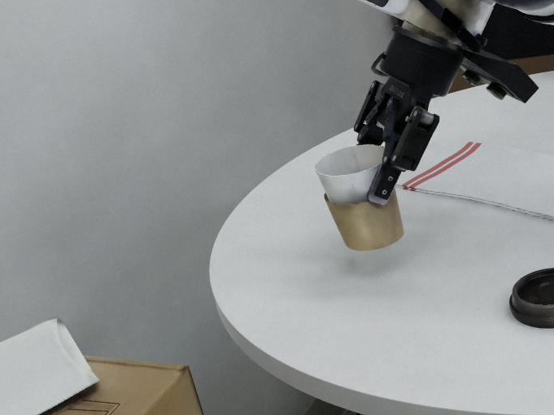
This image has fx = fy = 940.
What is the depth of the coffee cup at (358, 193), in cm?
100.2
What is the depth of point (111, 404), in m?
0.727
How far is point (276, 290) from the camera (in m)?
1.018
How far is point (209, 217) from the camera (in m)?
1.642
